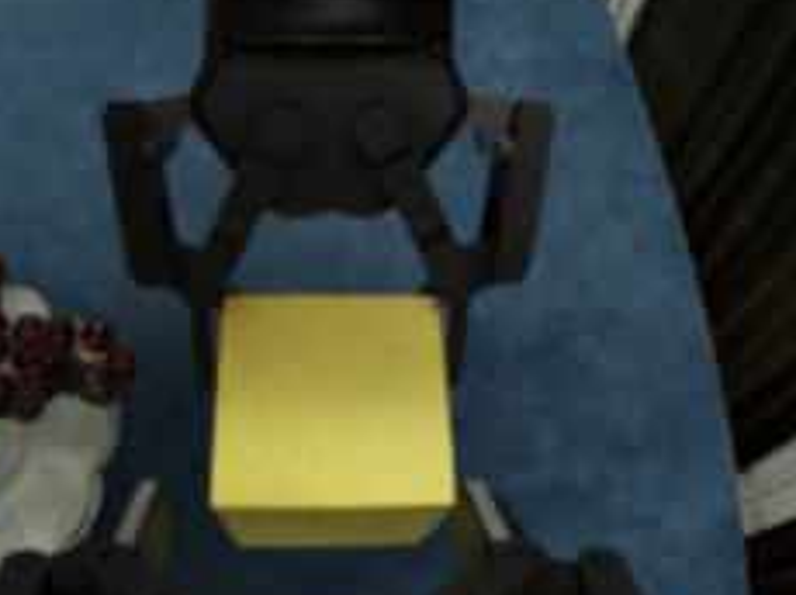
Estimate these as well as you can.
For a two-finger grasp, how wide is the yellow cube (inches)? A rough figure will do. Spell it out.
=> Three inches.
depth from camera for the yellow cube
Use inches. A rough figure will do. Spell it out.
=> Eight inches.
